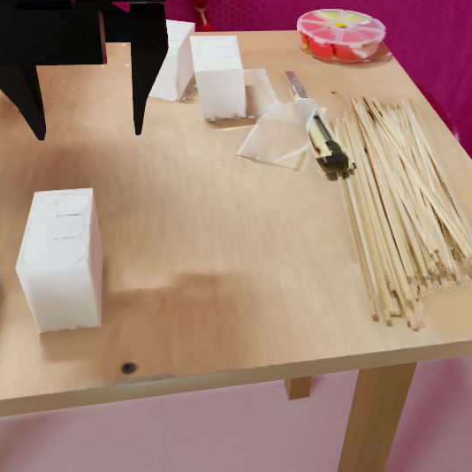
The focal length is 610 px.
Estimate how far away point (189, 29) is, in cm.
63.4
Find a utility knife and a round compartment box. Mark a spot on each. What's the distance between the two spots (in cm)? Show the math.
Utility knife: at (330, 163), depth ≈ 52.5 cm
Round compartment box: at (319, 28), depth ≈ 72.2 cm
Gap across the image ≈ 17.8 cm
Depth gap = 72.2 - 52.5 = 19.7 cm
Straight-line distance = √(gap across the image² + depth gap²) = √(17.8² + 19.7²) = 26.6 cm
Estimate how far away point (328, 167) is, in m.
0.527
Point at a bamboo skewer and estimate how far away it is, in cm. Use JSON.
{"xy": [455, 201], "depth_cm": 51.1}
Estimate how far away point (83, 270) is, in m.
0.359
